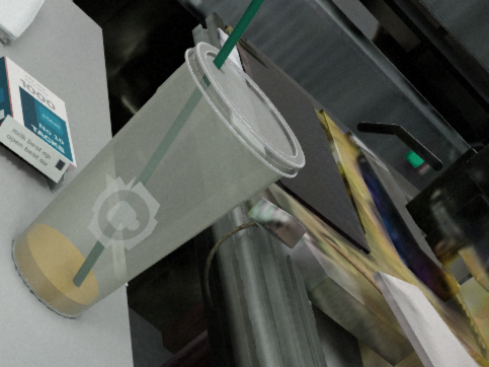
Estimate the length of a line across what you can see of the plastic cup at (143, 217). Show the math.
Physical span ≈ 7.3 cm
Edges: (93, 158), (172, 251)
Span in the image = √((172 − 93)² + (251 − 158)²) = 122 px
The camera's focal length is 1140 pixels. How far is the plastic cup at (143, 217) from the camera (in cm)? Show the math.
Depth = focal length × physical span / span in the image = 1140 × 7.3 / 122 = 68.2 cm
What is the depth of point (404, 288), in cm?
101.2
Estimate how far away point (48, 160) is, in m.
0.791
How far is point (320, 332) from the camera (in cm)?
102.3
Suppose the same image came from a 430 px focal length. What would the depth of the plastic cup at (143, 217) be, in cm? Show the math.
Depth = focal length × physical span / span in the image = 430 × 7.3 / 122 = 25.7 cm
